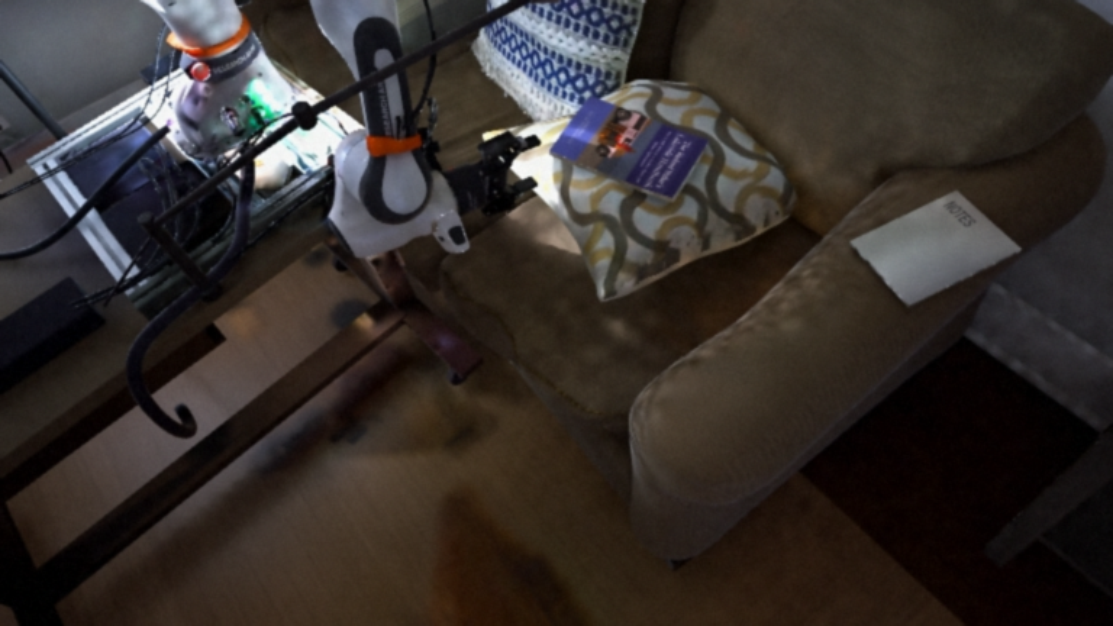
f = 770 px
[INFO] the white notepad @ (967, 238) distance from the book @ (609, 147) (m): 0.58
[INFO] more distant: the book or the white notepad: book
[INFO] the book length (m): 0.24
